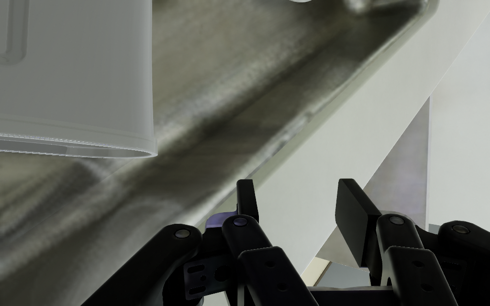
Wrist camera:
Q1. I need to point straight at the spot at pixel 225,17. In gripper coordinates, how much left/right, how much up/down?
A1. 40 millimetres left / 78 millimetres up

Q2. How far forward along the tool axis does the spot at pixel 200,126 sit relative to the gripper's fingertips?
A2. roughly 209 millimetres

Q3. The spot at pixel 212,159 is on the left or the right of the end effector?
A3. left

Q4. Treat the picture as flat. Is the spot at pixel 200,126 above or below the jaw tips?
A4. above

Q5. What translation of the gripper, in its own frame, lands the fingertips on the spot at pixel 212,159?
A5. 48 millimetres left / 33 millimetres down / 139 millimetres forward

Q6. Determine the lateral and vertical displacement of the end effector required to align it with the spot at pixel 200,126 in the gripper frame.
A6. 63 millimetres left / 24 millimetres down

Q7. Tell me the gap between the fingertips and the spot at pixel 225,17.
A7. roughly 309 millimetres

